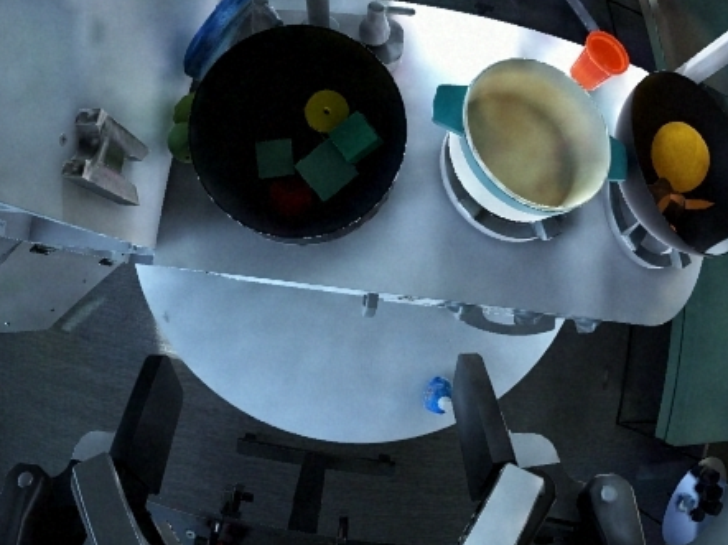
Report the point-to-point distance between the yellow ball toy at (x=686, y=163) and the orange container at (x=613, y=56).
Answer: 13.5 centimeters
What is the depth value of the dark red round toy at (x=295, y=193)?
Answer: 34.8 centimeters
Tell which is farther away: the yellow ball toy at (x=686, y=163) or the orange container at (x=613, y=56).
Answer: The orange container
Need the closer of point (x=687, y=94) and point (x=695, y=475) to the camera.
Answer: Point (x=687, y=94)
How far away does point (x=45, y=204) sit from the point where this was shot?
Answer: 18.0 centimeters
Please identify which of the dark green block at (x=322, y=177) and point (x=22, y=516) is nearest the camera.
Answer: Point (x=22, y=516)
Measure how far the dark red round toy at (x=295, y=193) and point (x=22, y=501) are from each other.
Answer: 31.2 centimeters
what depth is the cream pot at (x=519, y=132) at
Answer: 32.8 centimeters
